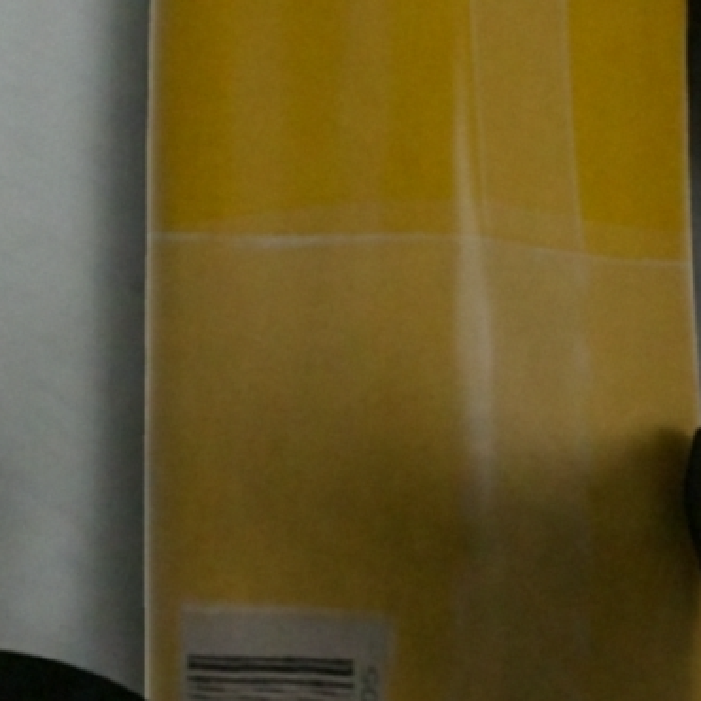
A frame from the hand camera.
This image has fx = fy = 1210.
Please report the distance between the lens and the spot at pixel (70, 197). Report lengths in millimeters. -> 176 millimeters
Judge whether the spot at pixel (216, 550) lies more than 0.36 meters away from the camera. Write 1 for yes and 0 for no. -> 0
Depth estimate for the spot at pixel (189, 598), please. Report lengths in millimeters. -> 146 millimeters
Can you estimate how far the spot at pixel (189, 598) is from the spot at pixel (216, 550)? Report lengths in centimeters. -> 0.7 centimeters
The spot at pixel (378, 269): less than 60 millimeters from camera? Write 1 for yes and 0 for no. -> 0
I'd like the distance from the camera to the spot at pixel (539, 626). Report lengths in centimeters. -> 14.4 centimeters
